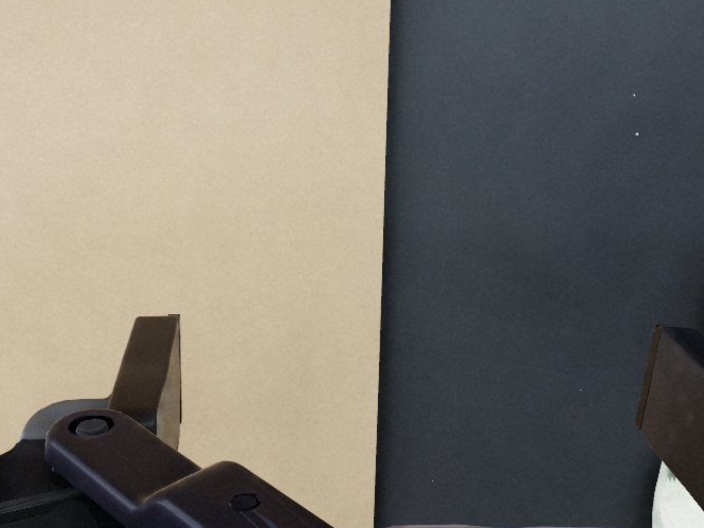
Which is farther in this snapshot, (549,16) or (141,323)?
(549,16)

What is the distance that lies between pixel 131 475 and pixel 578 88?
0.232 m

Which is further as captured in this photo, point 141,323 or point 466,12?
point 466,12

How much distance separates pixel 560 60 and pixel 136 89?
0.136 m

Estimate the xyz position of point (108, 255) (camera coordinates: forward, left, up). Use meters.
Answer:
(0.292, 0.083, 0.003)

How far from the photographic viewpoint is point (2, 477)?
4.19 inches

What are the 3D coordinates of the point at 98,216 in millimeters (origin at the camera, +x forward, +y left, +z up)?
(288, 85, 16)

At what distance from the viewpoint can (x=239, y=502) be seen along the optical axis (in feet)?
0.289

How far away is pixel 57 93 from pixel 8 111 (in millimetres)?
17

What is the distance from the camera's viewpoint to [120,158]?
0.925 ft

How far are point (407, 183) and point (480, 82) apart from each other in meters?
0.040

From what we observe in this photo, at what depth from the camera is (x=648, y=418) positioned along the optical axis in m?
0.163

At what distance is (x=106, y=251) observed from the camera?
0.957 feet

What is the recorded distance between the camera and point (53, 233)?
0.289 m

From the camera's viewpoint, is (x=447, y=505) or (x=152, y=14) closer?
(x=152, y=14)

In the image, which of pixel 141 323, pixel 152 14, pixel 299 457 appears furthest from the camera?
pixel 299 457

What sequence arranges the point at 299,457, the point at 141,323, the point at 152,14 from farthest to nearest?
the point at 299,457 > the point at 152,14 > the point at 141,323

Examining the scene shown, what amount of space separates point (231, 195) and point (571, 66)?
0.386 feet

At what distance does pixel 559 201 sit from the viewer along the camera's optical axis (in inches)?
11.98

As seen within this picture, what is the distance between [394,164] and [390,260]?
0.034 m

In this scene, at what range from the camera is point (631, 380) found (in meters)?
0.329

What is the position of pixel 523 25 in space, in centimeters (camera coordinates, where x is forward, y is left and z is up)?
(28.4, -5.4, 7.5)

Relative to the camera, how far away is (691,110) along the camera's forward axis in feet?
0.980
